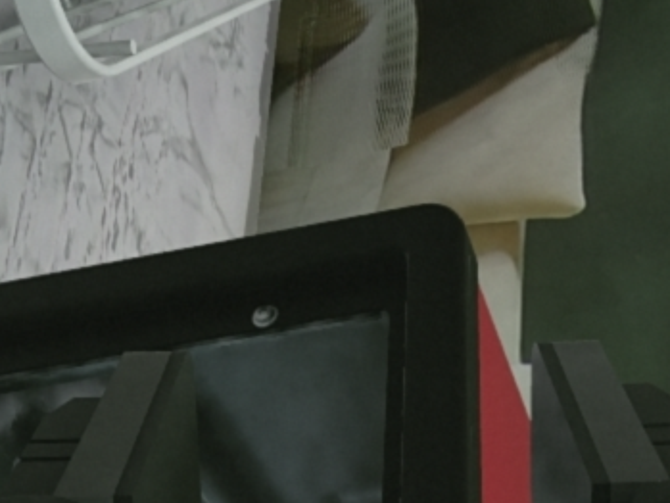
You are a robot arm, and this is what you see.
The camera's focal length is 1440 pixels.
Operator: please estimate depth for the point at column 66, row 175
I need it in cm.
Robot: About 56.9 centimetres.
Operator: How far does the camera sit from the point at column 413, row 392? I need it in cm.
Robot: About 27.5 centimetres.
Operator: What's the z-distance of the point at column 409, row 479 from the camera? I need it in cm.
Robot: About 26.2 centimetres.
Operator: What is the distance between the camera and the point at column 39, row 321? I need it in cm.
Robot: About 32.8 centimetres.
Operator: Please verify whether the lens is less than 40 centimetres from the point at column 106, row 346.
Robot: Yes.
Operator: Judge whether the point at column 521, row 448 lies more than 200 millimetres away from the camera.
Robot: Yes.
